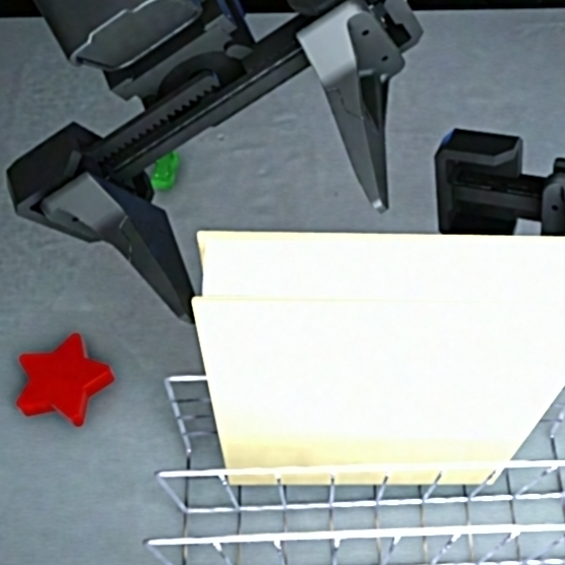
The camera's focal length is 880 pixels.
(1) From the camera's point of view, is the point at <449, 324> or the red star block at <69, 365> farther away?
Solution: red star block at <69, 365>
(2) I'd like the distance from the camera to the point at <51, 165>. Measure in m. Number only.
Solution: 0.379
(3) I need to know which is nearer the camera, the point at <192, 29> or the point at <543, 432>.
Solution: point at <192, 29>
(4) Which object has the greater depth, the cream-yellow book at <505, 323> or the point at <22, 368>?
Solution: point at <22, 368>
